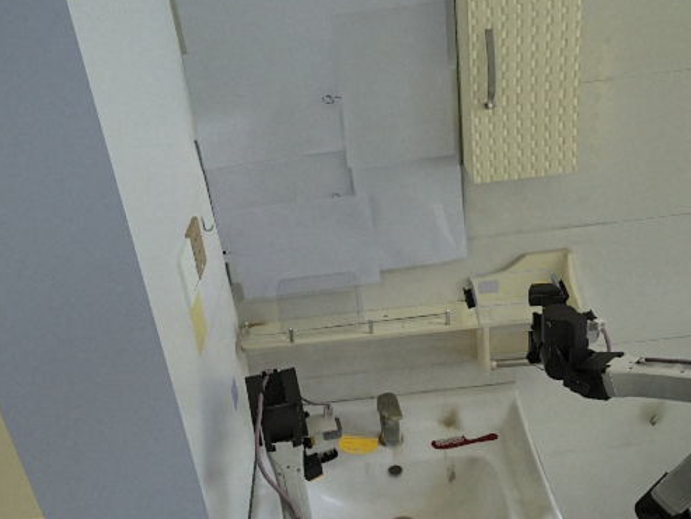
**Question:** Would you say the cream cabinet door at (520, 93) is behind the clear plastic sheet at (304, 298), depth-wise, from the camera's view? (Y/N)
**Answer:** N

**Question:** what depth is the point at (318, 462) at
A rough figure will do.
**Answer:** 1.6 m

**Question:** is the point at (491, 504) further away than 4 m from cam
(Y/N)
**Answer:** N

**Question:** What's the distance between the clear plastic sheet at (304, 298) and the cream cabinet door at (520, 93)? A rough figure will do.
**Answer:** 0.6 m

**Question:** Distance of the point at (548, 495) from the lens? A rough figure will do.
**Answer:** 1.5 m

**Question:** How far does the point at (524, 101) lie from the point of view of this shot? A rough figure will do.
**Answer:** 1.4 m

